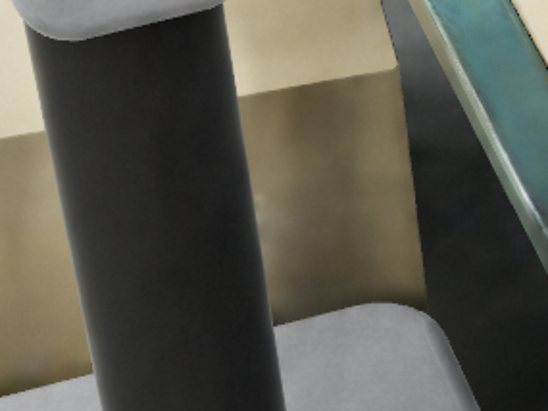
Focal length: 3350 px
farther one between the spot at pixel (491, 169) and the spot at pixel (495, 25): the spot at pixel (491, 169)
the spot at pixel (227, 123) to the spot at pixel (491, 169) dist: 3.4ft
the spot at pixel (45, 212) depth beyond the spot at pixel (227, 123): 1.5ft
